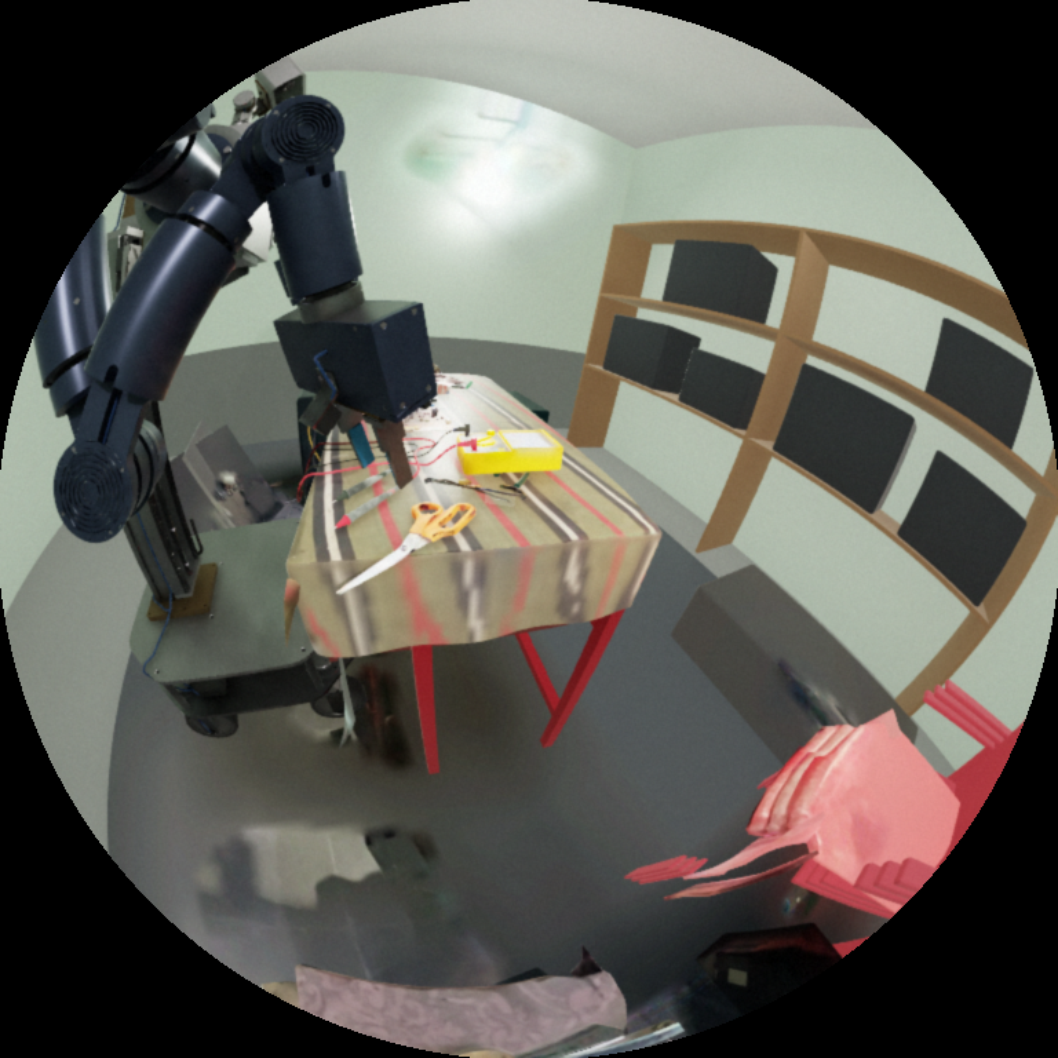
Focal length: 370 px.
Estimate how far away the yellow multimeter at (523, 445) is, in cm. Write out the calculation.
Actual size ≈ 16.2 cm
Endpoints: (457, 449), (560, 444)
Size in the image = sqrt((560 - 457)^2 + (449 - 444)^2) = 103 px
Distance from the camera = focal length * actual size / size in the image = 370 * 16.2 / 103 = 58.2 cm
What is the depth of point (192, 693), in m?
0.536
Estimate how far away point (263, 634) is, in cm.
60.5
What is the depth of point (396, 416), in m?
0.228
